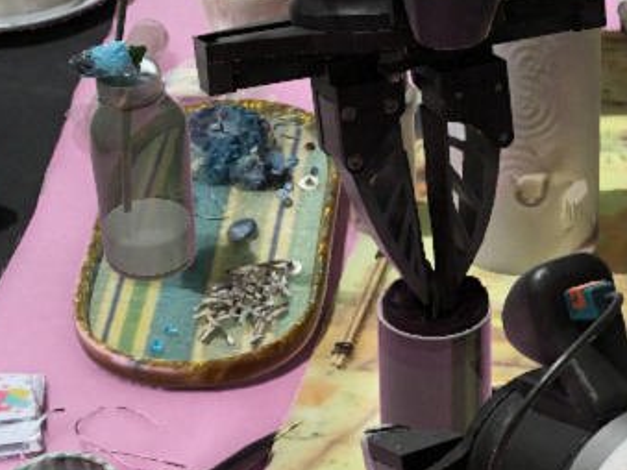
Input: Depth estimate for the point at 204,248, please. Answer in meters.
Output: 1.29 m.
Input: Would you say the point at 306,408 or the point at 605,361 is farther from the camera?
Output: The point at 306,408.
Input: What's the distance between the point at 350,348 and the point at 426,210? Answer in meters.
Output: 0.13 m.
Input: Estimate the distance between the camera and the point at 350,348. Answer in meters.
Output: 1.21 m.
